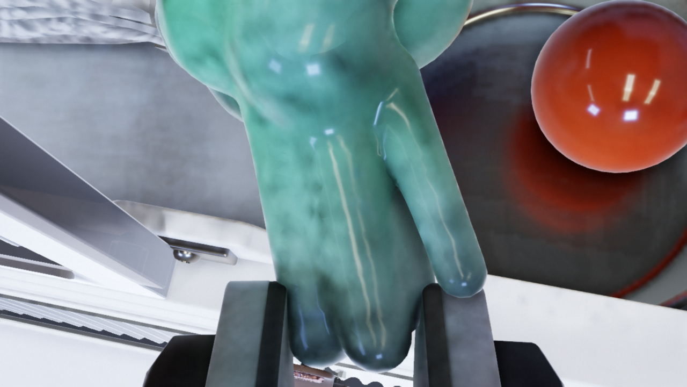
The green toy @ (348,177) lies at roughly 7.3 centimeters from the camera.
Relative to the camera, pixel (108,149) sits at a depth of 20.2 centimeters.
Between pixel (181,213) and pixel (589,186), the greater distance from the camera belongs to pixel (589,186).
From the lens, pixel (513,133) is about 19.2 centimeters away.
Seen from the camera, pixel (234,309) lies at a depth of 7.7 centimeters.
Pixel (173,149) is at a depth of 20.1 centimeters.
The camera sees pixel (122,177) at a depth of 20.0 centimeters.
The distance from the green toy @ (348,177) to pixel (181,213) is 7.8 centimeters.
